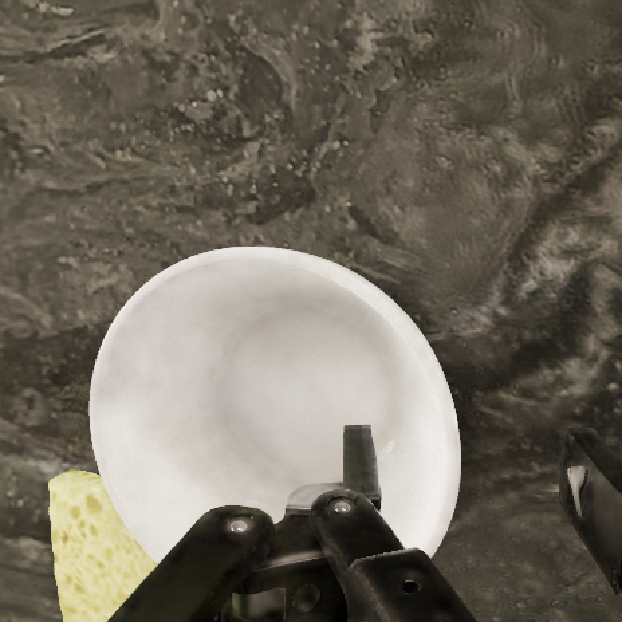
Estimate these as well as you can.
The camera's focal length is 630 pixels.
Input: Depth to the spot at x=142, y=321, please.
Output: Roughly 203 mm.
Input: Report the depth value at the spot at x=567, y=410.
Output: Approximately 210 mm.
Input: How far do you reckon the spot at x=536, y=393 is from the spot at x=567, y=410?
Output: 11 mm
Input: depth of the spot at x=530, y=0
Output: Depth: 187 mm.
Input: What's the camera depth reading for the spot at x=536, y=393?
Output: Estimated at 212 mm.
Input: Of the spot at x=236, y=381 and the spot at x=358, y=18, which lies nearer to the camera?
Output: Looks like the spot at x=358, y=18.
